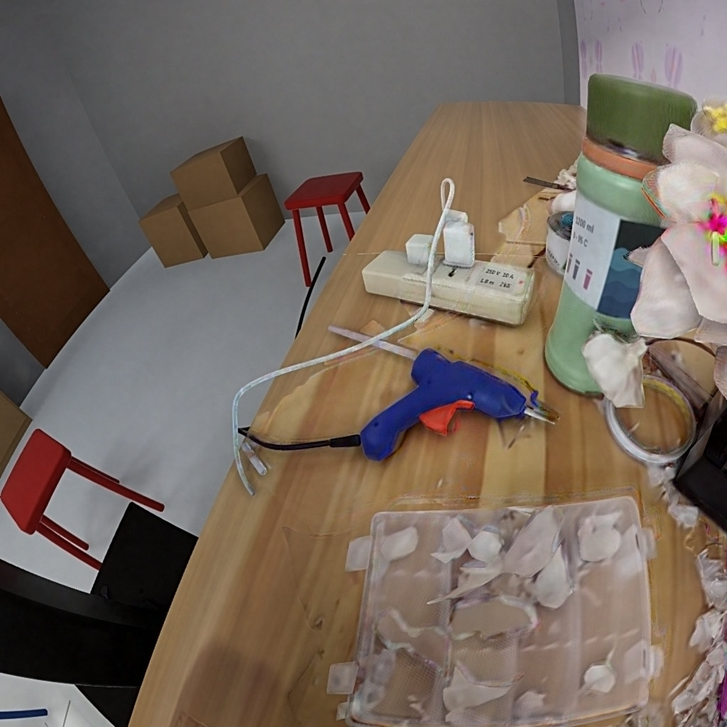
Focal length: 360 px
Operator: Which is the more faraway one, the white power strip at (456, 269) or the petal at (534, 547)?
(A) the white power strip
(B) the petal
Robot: (A) the white power strip
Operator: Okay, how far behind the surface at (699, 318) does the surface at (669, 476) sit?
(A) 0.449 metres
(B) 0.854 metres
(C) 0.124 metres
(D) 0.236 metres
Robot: (C) 0.124 metres
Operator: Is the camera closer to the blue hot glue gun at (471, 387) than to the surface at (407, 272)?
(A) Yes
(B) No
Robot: (A) Yes
